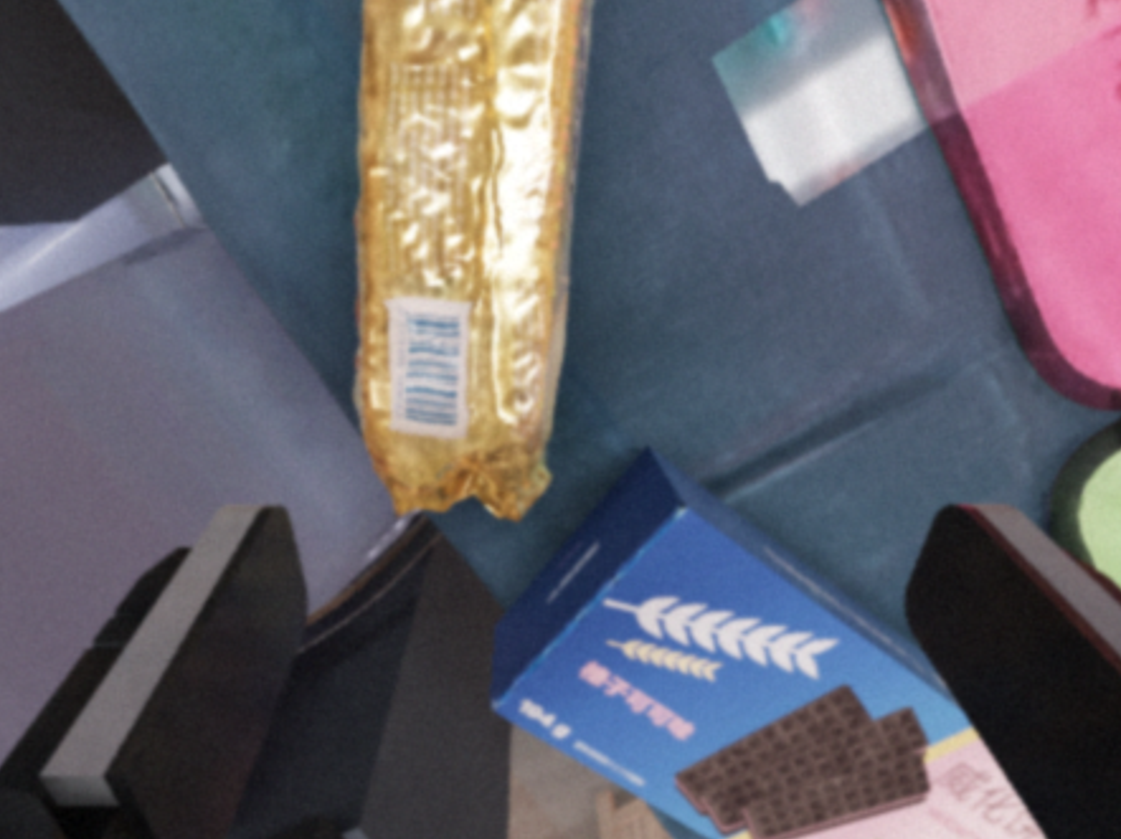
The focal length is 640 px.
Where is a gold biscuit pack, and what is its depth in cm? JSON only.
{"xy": [500, 67], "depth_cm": 14.3}
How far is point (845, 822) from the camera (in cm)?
22.9
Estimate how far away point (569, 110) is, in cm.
15.0
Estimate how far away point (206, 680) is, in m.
0.06
